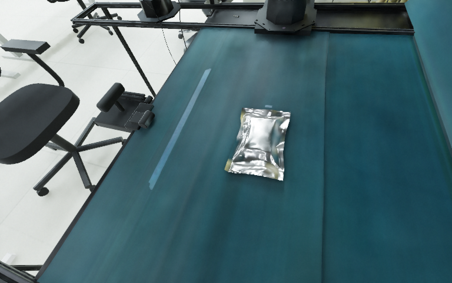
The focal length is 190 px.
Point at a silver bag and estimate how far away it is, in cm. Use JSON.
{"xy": [262, 155], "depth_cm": 40.4}
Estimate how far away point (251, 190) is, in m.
0.380
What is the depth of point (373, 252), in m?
0.304
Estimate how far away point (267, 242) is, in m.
0.329
